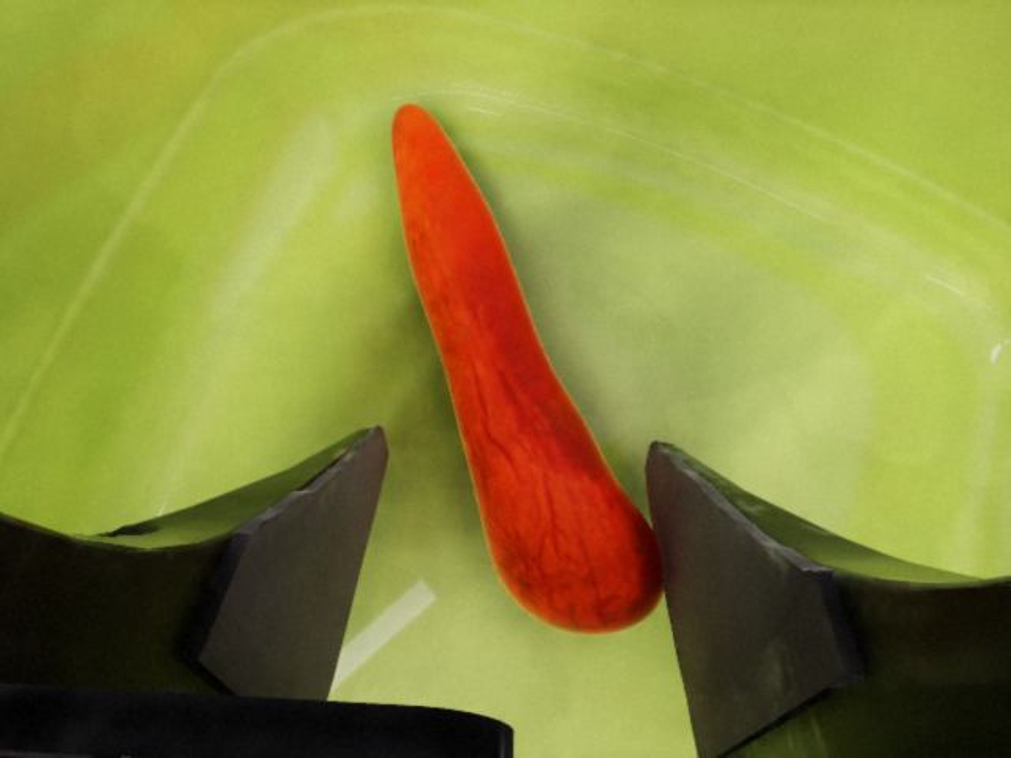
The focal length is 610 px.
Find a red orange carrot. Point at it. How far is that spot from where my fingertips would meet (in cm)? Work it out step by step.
Where the fingertips would meet: pixel (518, 425), depth ≈ 14.6 cm
Red orange carrot: pixel (529, 450), depth ≈ 13.8 cm
Ahead = object depth - fingertip depth = 13.8 - 14.6 = -0.8 cm
Right of the fingertips ≈ 0.2 cm
Down from the fingertips ≈ 0.5 cm
Straight-line distance = √(ahead² + right² + down²) = √((-0.8)² + 0.2² + 0.5²) = 1.0 cm
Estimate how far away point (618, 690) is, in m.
0.165
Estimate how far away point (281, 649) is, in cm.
9.4
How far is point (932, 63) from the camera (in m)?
0.136
